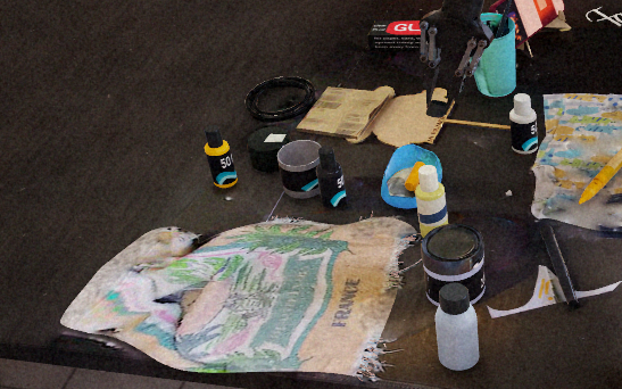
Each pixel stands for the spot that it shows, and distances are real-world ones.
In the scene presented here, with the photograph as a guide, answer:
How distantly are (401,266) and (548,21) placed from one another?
0.583 m

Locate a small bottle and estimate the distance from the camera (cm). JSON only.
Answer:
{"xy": [524, 126], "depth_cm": 158.4}

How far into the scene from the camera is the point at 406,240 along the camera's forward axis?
1.501 m

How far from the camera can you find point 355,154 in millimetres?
1673

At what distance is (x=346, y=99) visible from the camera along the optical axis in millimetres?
1773

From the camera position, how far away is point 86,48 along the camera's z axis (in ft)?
6.680

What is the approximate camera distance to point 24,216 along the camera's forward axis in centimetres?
166.5

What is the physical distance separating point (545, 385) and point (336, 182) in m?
0.416

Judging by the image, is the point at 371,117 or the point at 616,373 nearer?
the point at 616,373

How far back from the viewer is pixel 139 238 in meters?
1.577

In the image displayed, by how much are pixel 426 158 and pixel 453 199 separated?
0.080 metres

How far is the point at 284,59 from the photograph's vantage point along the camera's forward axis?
1912mm

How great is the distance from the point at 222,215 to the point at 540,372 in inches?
20.18

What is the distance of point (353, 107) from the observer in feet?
5.750

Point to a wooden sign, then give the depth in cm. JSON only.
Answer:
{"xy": [400, 129], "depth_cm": 170.0}

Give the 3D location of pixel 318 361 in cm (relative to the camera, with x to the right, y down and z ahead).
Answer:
(0.9, 19.1, 135.1)

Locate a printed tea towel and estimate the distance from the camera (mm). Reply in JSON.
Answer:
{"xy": [240, 283], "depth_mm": 1472}

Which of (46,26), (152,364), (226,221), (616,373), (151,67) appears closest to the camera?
(616,373)

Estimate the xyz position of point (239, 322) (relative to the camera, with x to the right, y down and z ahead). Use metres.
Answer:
(-0.086, 0.154, 1.418)
